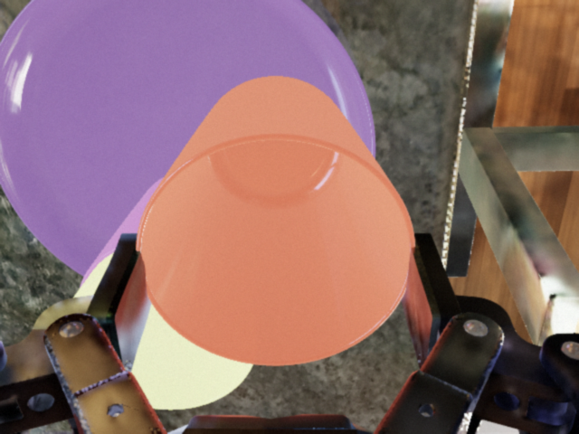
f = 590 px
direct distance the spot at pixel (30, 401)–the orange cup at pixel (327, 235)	4.7 inches
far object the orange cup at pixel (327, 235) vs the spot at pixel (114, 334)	the orange cup at pixel (327, 235)
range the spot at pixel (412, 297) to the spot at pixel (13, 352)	3.8 inches
